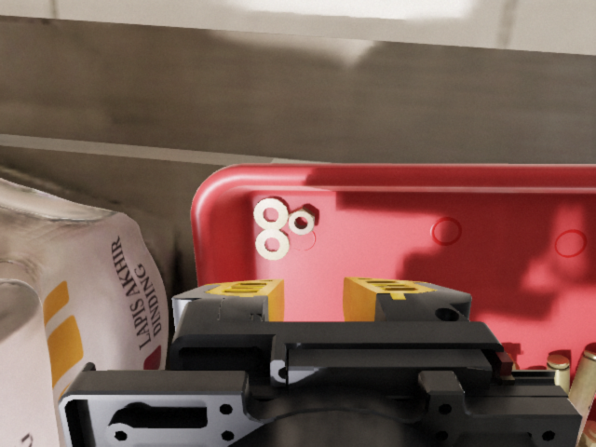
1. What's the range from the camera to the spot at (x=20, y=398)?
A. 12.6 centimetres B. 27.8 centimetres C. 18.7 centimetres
C
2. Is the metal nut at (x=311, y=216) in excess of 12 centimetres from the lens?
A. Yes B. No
A
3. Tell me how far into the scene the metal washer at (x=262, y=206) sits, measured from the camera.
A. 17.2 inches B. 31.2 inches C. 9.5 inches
C
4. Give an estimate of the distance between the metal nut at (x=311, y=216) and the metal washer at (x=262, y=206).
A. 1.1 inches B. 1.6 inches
A
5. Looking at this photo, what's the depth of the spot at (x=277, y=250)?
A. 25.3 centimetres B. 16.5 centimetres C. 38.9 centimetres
A
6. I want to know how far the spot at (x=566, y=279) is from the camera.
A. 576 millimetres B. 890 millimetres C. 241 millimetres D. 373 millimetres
C
